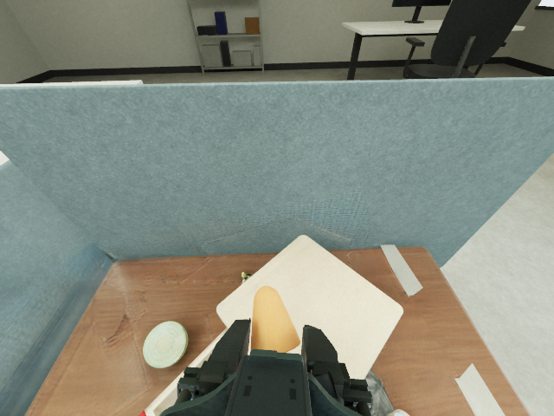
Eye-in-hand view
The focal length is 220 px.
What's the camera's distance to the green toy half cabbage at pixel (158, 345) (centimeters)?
27.5 centimeters

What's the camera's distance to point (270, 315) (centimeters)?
15.5 centimeters

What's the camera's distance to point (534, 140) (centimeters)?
27.7 centimeters

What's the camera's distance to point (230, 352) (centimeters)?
12.2 centimeters

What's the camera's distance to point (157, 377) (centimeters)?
28.0 centimeters

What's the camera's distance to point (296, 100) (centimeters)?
23.2 centimeters

